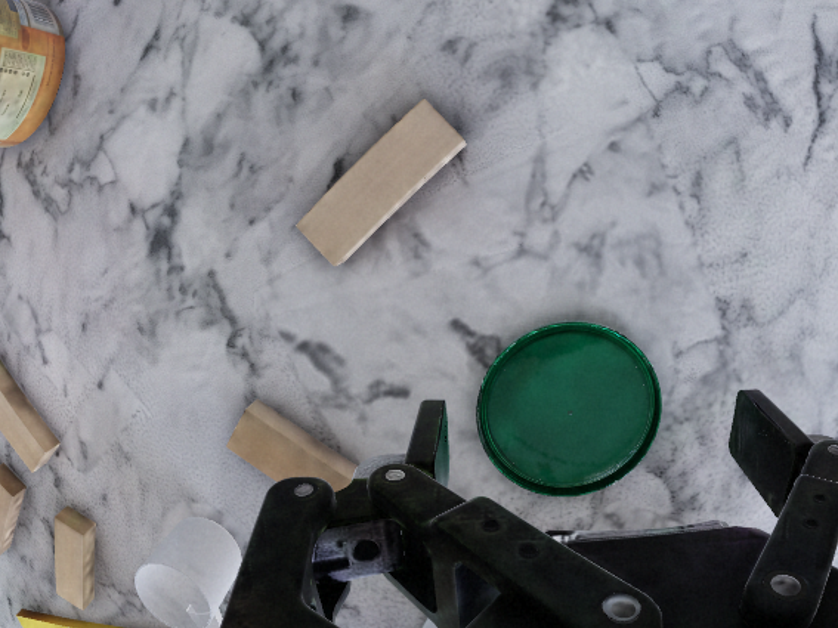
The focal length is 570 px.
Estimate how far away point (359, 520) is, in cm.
10.7
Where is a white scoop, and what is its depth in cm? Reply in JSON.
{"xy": [175, 577], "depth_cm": 27.0}
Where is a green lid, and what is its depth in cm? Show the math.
Location: (550, 411)
Edges: (475, 409), (661, 409)
Size in the image = 661 − 475 = 186 px
Real size ≈ 8.9 cm
Depth = focal length × real size / size in the image = 570 × 8.9 / 186 = 27.3 cm
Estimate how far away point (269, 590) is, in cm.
7.8
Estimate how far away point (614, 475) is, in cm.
27.0
